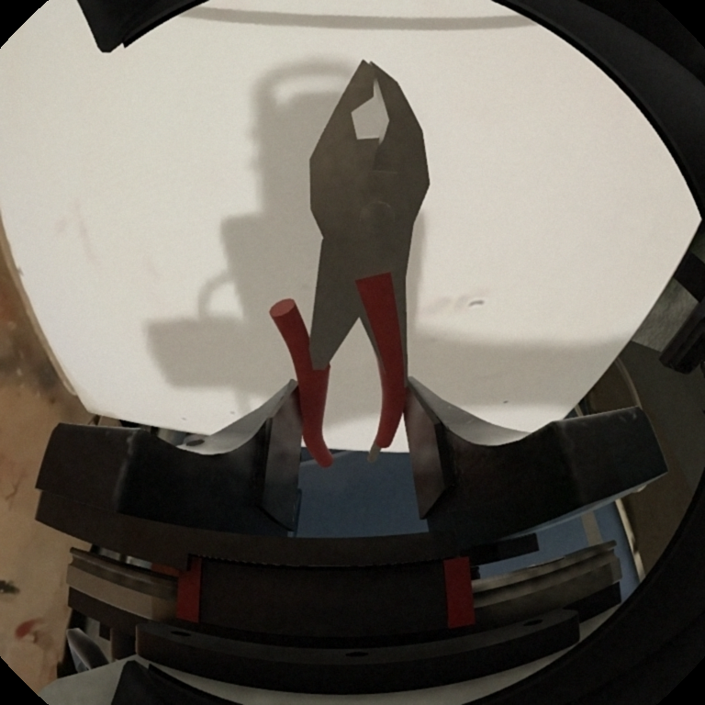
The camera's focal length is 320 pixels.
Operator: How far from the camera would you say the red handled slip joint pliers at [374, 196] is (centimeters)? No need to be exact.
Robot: 8 cm
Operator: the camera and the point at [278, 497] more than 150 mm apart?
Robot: no
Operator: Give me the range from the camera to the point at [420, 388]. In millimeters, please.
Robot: 124 mm
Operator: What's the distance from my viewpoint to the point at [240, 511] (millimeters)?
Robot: 69 mm
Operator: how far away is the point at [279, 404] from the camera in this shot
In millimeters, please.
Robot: 110 mm
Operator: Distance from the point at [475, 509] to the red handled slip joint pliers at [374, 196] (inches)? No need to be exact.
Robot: 3 in
